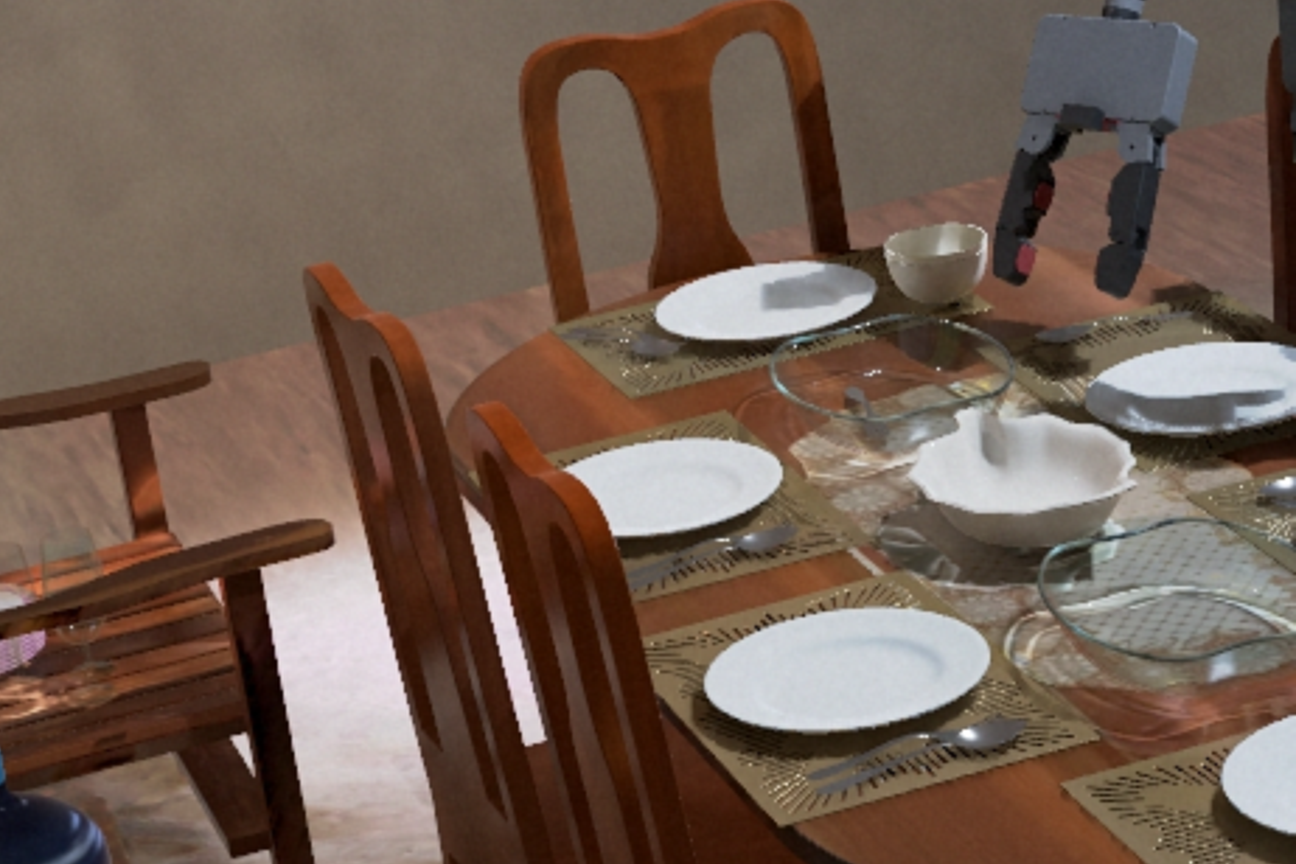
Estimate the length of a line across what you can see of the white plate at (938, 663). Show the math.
Actual size ~ 25.9 cm
Edge pixels: (710, 670), (986, 670)
Size in pixels = 986 - 710 = 276 px
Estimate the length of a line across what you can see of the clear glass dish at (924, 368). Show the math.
Actual size ~ 24.9 cm
Edge pixels: (774, 385), (1009, 385)
Size in pixels = 1009 - 774 = 235 px
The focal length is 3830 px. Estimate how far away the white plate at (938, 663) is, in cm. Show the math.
Depth = focal length * actual size / size in pixels = 3830 * 25.9 / 276 = 359.4 cm
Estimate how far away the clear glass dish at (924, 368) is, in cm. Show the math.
Depth = focal length * actual size / size in pixels = 3830 * 24.9 / 235 = 405.8 cm
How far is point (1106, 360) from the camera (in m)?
4.203
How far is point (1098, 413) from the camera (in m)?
3.996
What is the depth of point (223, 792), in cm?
488.7
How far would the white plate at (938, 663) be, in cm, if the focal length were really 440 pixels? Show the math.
Depth = focal length * actual size / size in pixels = 440 * 25.9 / 276 = 41.3 cm
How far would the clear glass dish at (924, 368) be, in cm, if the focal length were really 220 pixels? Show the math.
Depth = focal length * actual size / size in pixels = 220 * 24.9 / 235 = 23.3 cm
